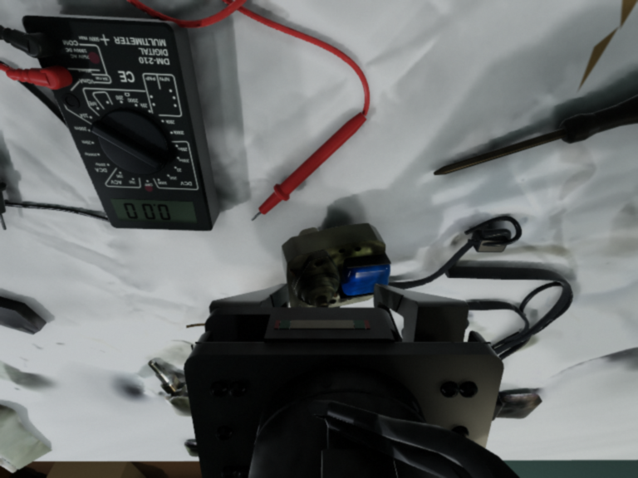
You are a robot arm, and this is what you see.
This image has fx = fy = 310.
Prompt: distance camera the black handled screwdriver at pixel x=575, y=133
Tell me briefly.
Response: Approximately 184 mm.

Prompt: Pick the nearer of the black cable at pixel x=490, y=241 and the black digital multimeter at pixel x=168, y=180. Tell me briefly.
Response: Looks like the black digital multimeter.

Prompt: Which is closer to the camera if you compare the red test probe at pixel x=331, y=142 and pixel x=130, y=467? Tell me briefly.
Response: The red test probe at pixel x=331, y=142 sits closer.

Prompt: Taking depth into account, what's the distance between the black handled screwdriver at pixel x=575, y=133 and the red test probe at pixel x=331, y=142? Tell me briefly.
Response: Straight line: 144 mm.

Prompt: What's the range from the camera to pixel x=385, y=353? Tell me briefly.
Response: 97 mm from the camera.

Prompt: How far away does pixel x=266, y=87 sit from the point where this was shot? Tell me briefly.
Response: 183 mm from the camera.

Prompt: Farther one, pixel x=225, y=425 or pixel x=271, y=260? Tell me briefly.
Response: Pixel x=271, y=260.

